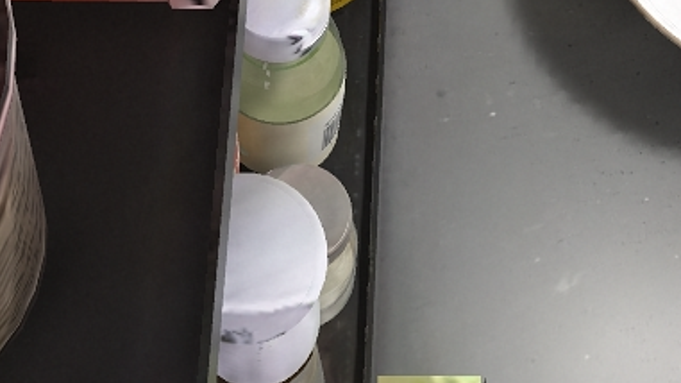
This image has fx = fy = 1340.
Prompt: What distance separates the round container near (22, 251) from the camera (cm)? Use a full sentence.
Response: The photo places the round container near (22, 251) at a depth of 23.3 centimetres.

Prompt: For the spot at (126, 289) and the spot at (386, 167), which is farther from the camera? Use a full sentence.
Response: Depth comparison of the spot at (126, 289) and the spot at (386, 167): the farther is the spot at (386, 167).

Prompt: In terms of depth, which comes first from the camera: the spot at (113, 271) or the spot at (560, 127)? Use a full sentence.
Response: The spot at (113, 271) and the spot at (560, 127) differ in depth, and the closer of them is the spot at (113, 271).

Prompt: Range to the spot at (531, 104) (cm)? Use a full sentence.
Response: In this image, the depth of the spot at (531, 104) is roughly 61.0 centimetres.

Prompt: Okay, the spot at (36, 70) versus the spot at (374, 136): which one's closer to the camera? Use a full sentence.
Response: Looking at the spot at (36, 70) and the spot at (374, 136), what sits nearer the lens is the spot at (36, 70).

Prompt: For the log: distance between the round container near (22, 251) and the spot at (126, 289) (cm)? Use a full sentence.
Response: The spot at (126, 289) lies at a distance from the round container near (22, 251) of about 3.4 centimetres.

